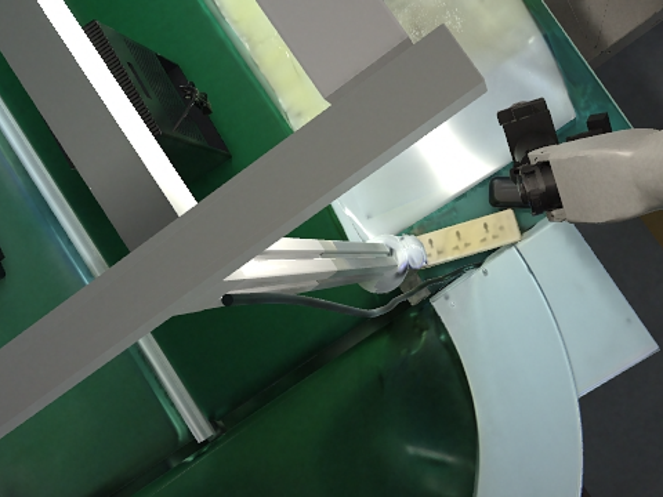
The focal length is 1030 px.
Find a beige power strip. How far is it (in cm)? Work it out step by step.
Location: (475, 229)
Edges: (461, 222), (471, 255)
Span in pixels = √((471 − 461)² + (255 − 222)²) = 34 px
Physical span ≈ 5.4 cm
Distance = focal length × physical span / span in pixels = 1030 × 5.4 / 34 = 163.6 cm
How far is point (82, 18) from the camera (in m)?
1.850
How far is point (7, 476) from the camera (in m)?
1.881
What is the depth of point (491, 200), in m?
1.631
